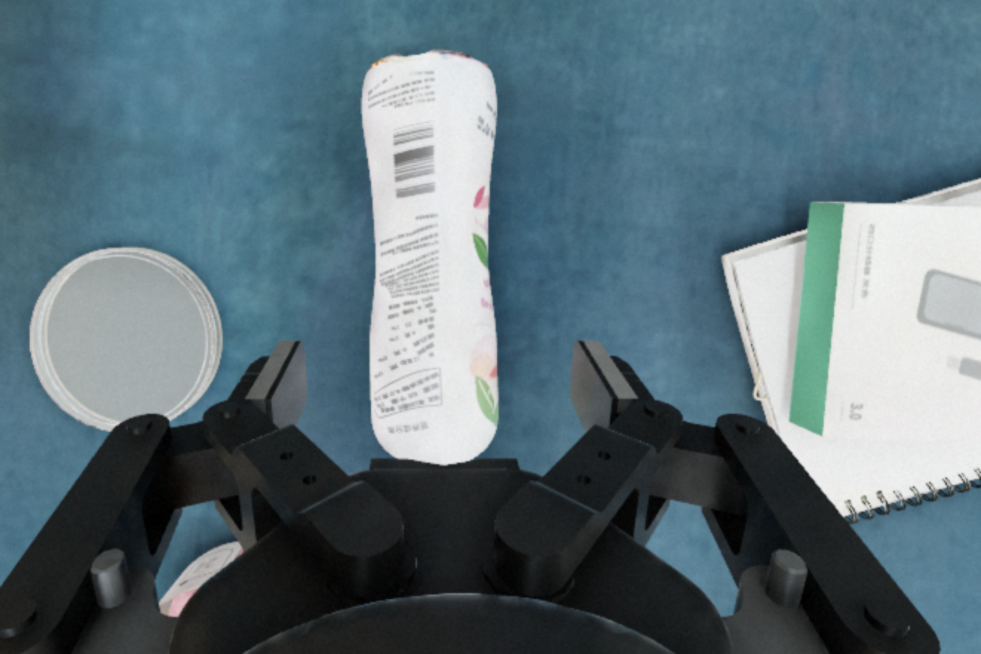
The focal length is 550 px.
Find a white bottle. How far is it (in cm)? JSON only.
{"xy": [416, 301], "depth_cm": 24.5}
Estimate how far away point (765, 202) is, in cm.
29.3
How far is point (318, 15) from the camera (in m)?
0.29
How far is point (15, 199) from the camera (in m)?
0.30
